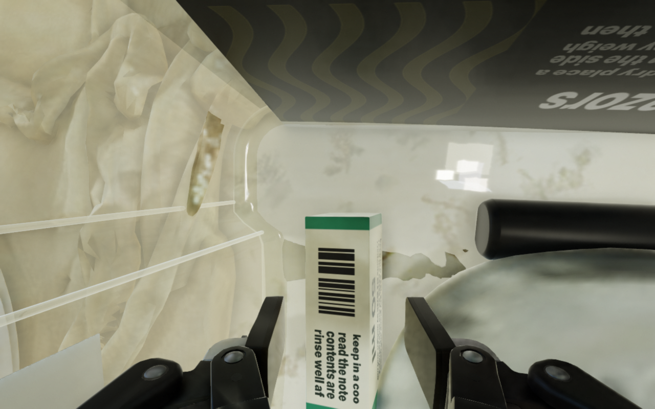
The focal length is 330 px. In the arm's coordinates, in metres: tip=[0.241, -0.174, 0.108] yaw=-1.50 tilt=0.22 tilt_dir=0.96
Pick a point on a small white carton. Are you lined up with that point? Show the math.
Small white carton: at (352, 332)
Going straight down, the gripper lands at: (347, 304)
Gap right in the picture ≈ 0.002 m
Gap up in the picture ≈ -0.013 m
Picture right, in the arm's axes = (cos(yaw), sin(yaw)) = (cos(-1.50), sin(-1.50)) = (0.071, -0.997)
Picture up, in the arm's axes = (-sin(yaw), cos(yaw)) = (0.997, 0.071)
Move = gap right * picture right + gap up * picture up = 0.002 * (0.071, -0.997) + (-0.013) * (0.997, 0.071) = (-0.013, -0.003) m
New position = tip + move = (0.241, -0.174) + (-0.013, -0.003) = (0.228, -0.177) m
Length of the move = sqrt((-0.013)^2 + (-0.003)^2) = 0.013 m
Lined up (within 0.02 m)? 0.013 < 0.02, so yes
